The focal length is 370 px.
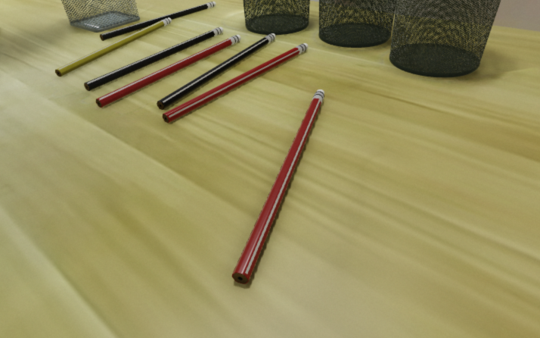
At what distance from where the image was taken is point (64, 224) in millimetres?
193

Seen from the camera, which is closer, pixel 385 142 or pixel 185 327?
pixel 185 327

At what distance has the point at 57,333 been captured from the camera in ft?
0.47

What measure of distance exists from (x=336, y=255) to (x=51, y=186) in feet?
0.56

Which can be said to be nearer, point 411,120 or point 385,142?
point 385,142

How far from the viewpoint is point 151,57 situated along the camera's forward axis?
0.37 m

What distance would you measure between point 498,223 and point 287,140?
12.9 cm

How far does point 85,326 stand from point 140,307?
2.1 centimetres

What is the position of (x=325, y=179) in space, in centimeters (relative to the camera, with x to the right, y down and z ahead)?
(3.2, 0.6, 21.4)

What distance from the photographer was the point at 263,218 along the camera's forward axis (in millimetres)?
180

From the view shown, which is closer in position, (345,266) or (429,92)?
(345,266)

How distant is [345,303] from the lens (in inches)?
5.89

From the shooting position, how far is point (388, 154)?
0.23m

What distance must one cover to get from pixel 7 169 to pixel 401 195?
0.791 feet

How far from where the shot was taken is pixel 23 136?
269mm

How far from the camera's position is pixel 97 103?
300 mm

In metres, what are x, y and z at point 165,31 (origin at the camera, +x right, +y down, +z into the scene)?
(-0.130, -0.170, 0.460)
